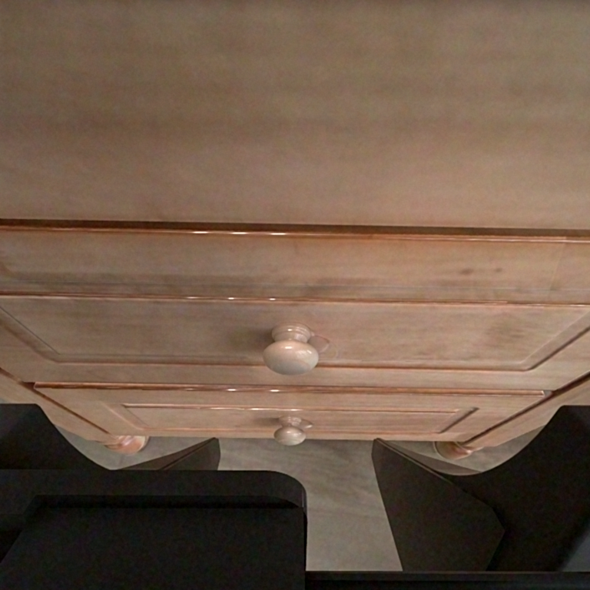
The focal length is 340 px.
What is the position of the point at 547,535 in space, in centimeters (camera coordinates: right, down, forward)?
(4.0, 3.8, 5.3)

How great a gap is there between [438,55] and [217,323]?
0.139 metres

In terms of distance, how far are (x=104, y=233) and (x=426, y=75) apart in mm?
113

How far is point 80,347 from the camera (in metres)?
0.198

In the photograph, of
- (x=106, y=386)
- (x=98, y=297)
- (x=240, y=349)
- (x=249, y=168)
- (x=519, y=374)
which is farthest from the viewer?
(x=106, y=386)

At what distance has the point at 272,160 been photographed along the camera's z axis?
9.8 centimetres

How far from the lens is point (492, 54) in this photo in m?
0.076

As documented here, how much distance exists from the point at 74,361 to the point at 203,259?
145 mm

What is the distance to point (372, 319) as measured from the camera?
0.555 ft

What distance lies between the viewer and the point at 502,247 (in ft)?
0.414

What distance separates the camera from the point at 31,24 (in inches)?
2.87

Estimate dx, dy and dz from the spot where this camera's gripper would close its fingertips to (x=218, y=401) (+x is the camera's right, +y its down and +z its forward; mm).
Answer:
(-62, 18, 119)

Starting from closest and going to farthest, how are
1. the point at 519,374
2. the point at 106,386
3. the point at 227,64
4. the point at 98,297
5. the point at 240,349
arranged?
the point at 227,64
the point at 98,297
the point at 240,349
the point at 519,374
the point at 106,386

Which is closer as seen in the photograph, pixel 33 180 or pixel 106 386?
pixel 33 180

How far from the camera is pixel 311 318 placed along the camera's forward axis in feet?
0.553

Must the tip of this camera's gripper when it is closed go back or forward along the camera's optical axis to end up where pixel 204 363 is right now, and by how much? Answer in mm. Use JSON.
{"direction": "forward", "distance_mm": 64}

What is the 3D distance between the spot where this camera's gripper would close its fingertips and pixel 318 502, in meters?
0.347

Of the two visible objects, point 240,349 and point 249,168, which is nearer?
point 249,168

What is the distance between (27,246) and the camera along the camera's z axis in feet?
0.424

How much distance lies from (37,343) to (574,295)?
284 mm

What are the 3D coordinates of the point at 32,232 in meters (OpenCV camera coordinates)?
(-0.096, -0.023, 0.123)

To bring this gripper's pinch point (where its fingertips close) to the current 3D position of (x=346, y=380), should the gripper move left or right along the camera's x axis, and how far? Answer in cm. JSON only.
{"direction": "right", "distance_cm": 3.6}

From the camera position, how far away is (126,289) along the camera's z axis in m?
0.154

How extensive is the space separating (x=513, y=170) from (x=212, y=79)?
0.289ft

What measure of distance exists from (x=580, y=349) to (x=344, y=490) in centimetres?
35.1

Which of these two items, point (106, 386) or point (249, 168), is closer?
point (249, 168)

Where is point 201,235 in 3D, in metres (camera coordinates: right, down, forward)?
(-0.034, -0.022, 0.123)
